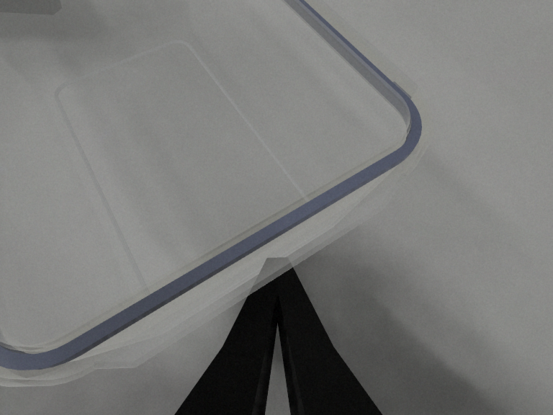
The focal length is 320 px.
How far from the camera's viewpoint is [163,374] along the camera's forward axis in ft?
0.439

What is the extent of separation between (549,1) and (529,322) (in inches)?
9.82

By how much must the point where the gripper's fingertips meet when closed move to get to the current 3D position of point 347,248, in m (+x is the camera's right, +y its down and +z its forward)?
(0.034, -0.001, 0.043)

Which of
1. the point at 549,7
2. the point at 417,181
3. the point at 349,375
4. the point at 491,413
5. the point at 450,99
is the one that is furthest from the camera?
the point at 549,7

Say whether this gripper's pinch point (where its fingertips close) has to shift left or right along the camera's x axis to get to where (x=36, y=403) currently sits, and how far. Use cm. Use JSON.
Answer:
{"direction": "left", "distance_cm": 9.6}

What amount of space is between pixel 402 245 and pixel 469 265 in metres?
0.032

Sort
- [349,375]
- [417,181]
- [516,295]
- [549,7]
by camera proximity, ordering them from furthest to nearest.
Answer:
1. [549,7]
2. [417,181]
3. [516,295]
4. [349,375]

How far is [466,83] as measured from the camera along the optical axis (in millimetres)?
207

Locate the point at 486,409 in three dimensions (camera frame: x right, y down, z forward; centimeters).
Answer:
(8.4, 8.1, 12.9)

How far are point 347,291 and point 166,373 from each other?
0.085m

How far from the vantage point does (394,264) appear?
0.509 ft

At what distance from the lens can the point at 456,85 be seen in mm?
206

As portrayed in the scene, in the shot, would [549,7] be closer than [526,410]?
No

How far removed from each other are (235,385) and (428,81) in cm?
21.1

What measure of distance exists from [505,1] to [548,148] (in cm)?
13.8

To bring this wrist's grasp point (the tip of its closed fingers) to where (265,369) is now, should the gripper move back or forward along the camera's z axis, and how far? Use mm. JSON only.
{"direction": "back", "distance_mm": 32}

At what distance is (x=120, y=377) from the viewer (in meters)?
0.133

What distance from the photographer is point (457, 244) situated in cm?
16.0

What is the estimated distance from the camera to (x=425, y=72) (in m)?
0.211

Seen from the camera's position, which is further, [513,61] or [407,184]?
[513,61]

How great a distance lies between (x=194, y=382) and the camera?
0.435ft

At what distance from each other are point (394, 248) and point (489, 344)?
0.056 metres

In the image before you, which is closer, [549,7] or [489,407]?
[489,407]

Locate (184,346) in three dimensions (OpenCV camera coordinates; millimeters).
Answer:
(-39, 60, 138)

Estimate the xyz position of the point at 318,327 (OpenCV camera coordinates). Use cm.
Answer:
(1.1, 3.1, 8.5)

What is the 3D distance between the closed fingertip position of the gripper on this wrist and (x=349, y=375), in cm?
4.8

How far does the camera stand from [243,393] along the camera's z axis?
0.069 metres
